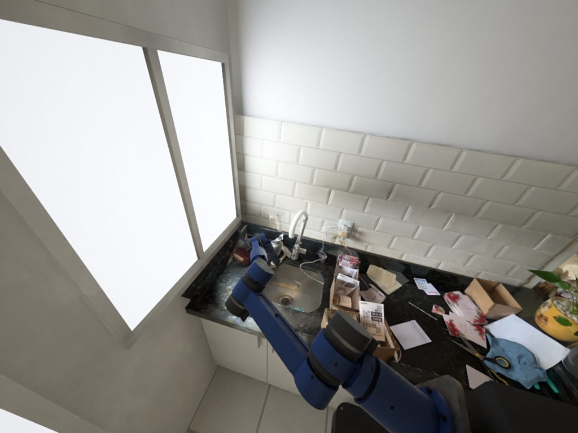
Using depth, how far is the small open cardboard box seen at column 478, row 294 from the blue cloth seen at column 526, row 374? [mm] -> 351 millimeters
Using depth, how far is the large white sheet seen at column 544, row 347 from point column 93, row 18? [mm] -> 1817 millimeters
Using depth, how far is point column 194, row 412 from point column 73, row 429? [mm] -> 1009 millimeters
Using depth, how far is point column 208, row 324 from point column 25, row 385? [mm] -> 731 millimeters
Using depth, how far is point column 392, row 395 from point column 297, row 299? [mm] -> 924 millimeters
